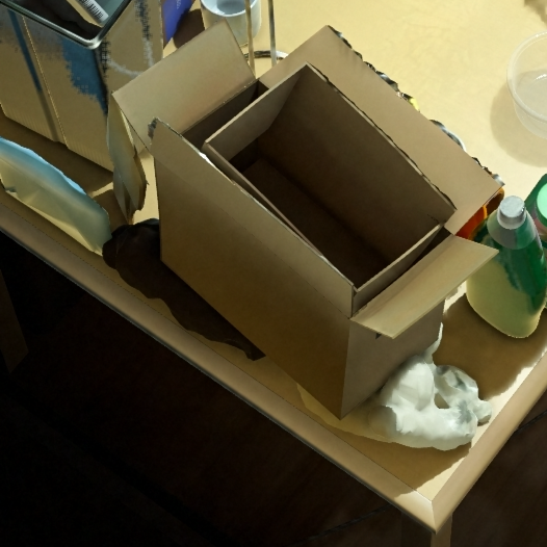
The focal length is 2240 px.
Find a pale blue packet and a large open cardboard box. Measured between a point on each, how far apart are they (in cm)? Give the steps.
Pale blue packet: at (36, 184), depth ~ 271.8 cm
Large open cardboard box: at (244, 187), depth ~ 238.0 cm
Difference in the image plane ~ 27.5 cm
Depth difference = 271.8 - 238.0 = 33.8 cm
Total distance = sqrt(difference in the image plane**2 + depth difference**2) = sqrt(27.5**2 + 33.8**2) = 43.6 cm
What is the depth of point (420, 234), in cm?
250.4
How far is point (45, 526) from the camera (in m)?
3.471
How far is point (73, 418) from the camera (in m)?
3.524
